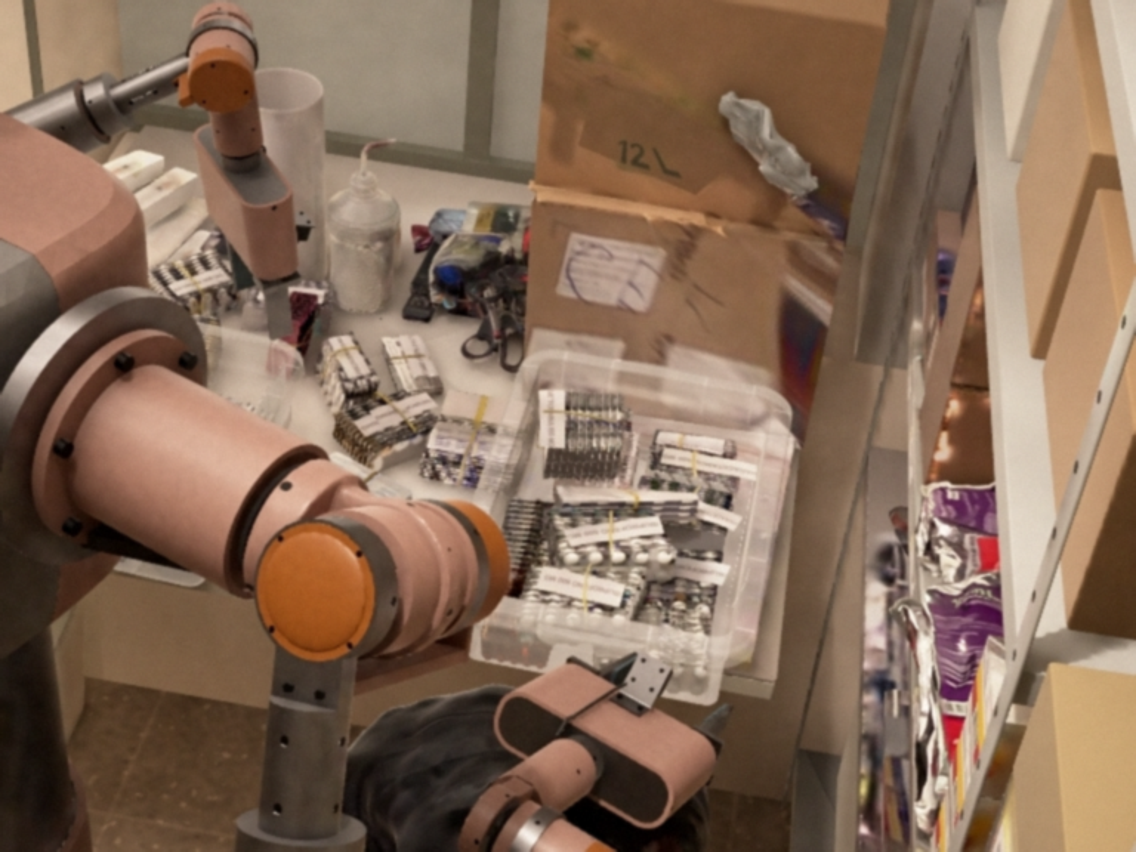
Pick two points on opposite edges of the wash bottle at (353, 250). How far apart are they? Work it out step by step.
True size ≈ 6.5 cm
Edges: (331, 250), (393, 250)
Size in pixels = 393 - 331 = 62 px
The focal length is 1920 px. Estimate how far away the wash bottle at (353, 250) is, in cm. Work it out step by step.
Distance from the camera = focal length * true size / size in pixels = 1920 * 6.5 / 62 = 201.3 cm
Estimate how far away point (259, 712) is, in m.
2.638
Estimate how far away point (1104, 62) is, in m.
1.165
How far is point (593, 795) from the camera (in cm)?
137.1
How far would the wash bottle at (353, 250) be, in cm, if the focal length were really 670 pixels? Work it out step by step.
Distance from the camera = focal length * true size / size in pixels = 670 * 6.5 / 62 = 70.2 cm
